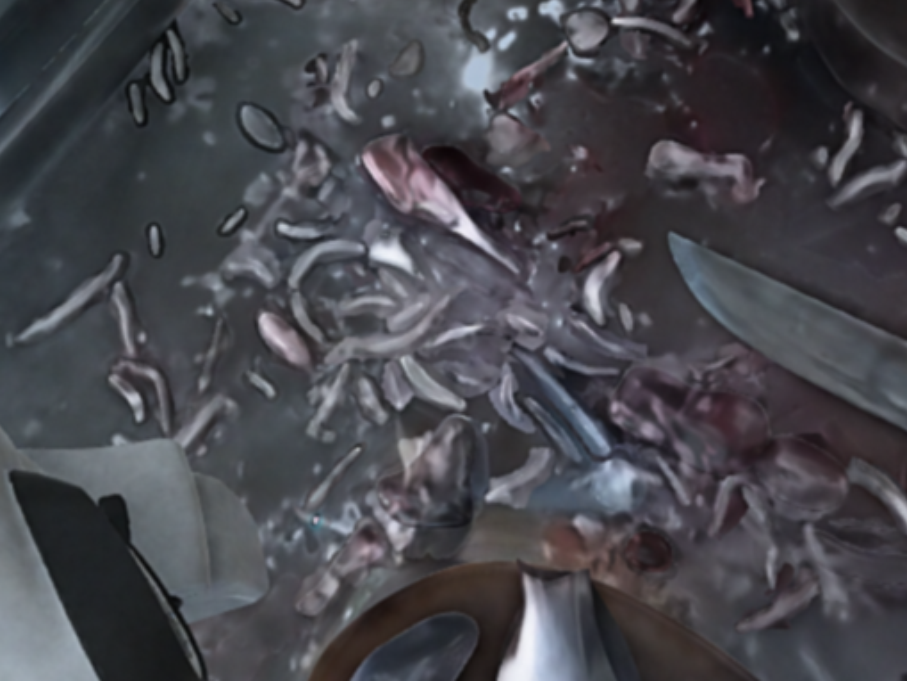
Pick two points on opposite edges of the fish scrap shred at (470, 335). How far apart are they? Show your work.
Real size ~ 5.5 cm
Edge pixels: (427, 338), (518, 333)
Size in the image = sqrt((518 - 427)**2 + (338 - 333)**2) = 91 px
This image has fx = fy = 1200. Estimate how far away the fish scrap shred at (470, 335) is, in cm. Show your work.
Distance = focal length * real size / size in the image = 1200 * 5.5 / 91 = 72.5 cm
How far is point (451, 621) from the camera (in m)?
0.535
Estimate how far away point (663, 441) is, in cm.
69.0
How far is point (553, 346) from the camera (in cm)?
72.7
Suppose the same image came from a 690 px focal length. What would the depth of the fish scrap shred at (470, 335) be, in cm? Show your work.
Distance = focal length * real size / size in the image = 690 * 5.5 / 91 = 41.7 cm
